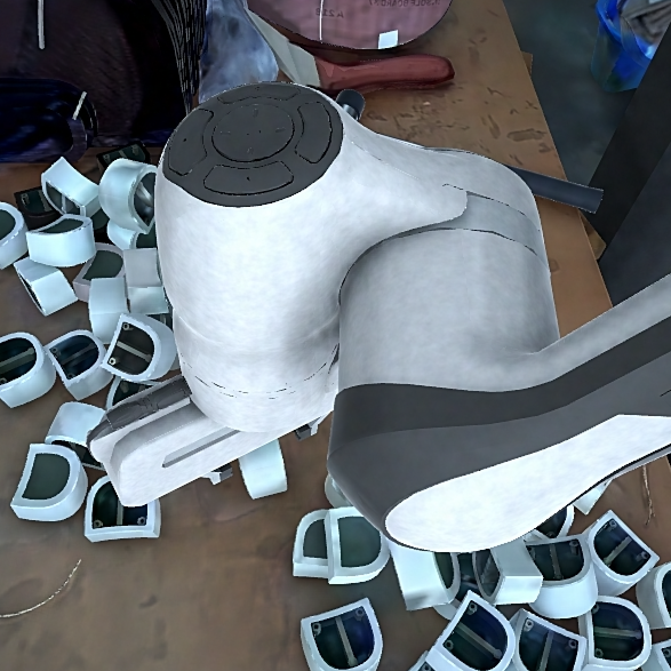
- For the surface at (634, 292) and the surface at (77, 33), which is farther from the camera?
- The surface at (634, 292)
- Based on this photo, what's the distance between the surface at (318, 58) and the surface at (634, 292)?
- Approx. 86.3 cm
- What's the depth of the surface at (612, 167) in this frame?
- Approx. 127.2 cm
